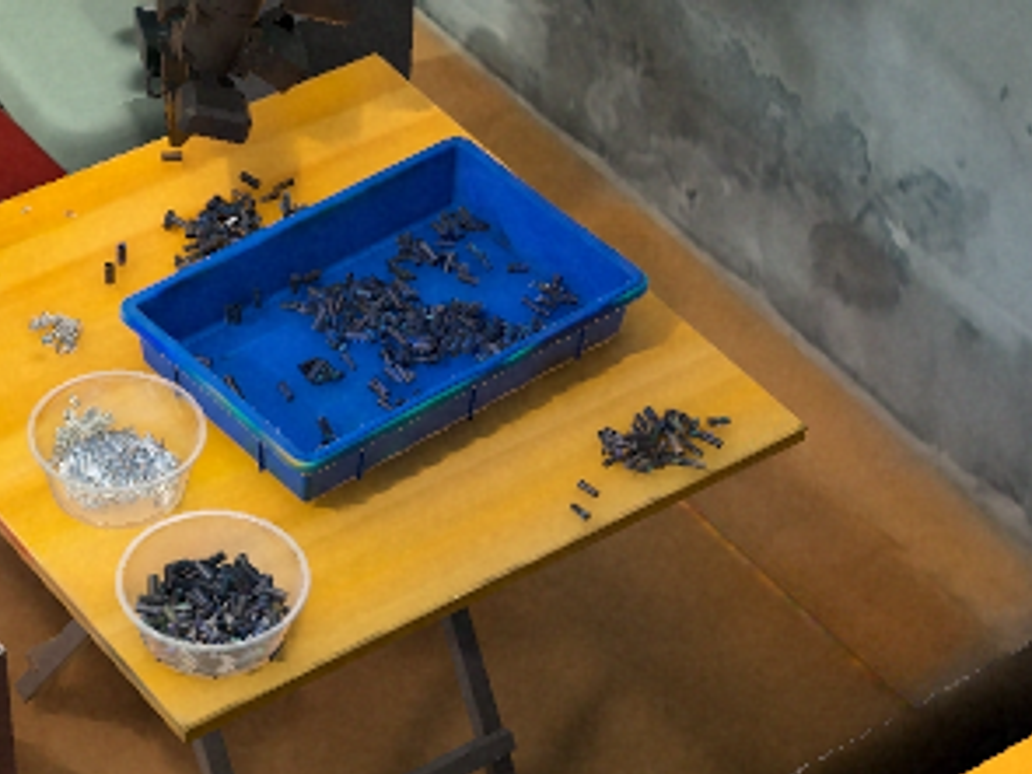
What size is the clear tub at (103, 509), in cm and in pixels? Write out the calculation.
True span ≈ 13.9 cm
Opposite edges: (27, 450), (202, 450)
Span in pixels = 202 − 27 = 175 px
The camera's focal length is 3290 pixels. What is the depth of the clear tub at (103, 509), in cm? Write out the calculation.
Distance from the camera = focal length × true span / span in pixels = 3290 × 13.9 / 175 = 261.3 cm
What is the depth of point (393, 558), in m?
2.551
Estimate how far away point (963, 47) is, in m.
3.101
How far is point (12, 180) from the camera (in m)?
3.182
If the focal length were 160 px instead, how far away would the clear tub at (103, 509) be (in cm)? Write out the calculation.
Distance from the camera = focal length × true span / span in pixels = 160 × 13.9 / 175 = 12.7 cm
